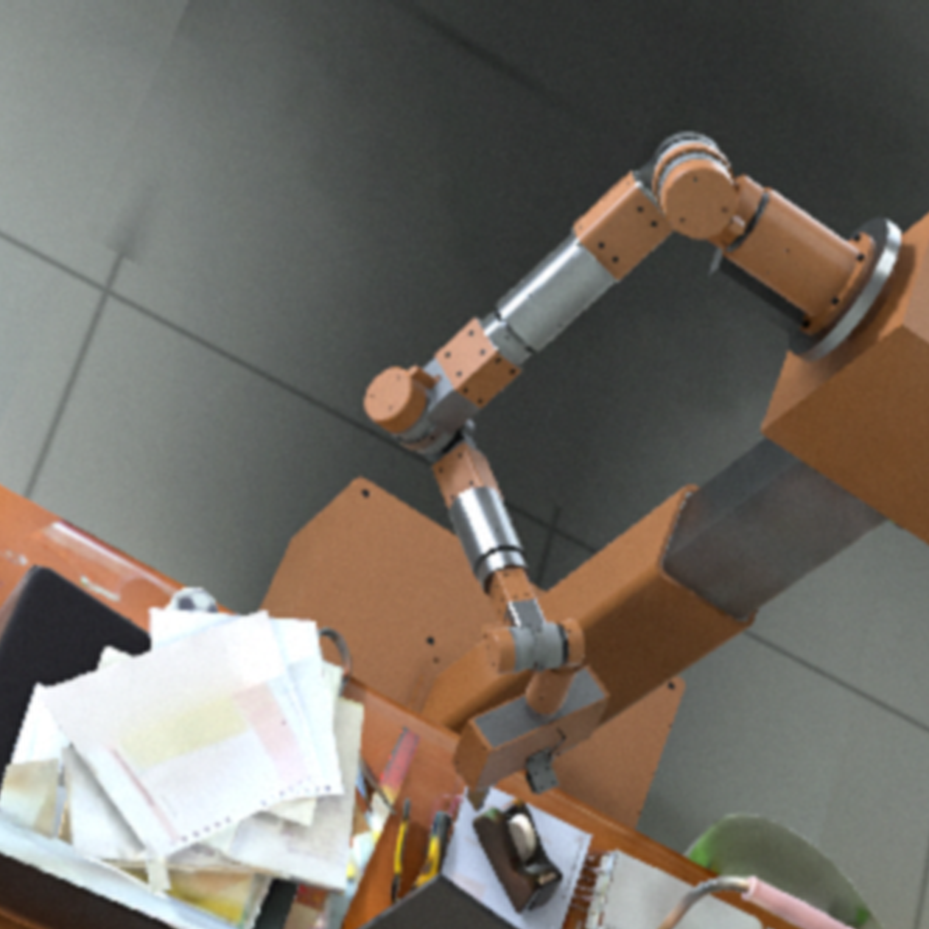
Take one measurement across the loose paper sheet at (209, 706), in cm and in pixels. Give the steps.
Real span ≈ 23.9 cm
Edges: (151, 626), (293, 822)
Span in the image = sqrt((293 - 151)^2 + (822 - 626)^2) = 242 px
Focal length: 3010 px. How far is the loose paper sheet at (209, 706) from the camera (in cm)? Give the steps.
Depth = focal length * real span / span in the image = 3010 * 23.9 / 242 = 297.3 cm
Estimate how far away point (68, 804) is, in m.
2.864
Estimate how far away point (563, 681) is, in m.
3.081
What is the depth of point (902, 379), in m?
3.055
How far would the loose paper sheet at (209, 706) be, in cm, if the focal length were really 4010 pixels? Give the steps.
Depth = focal length * real span / span in the image = 4010 * 23.9 / 242 = 396.0 cm
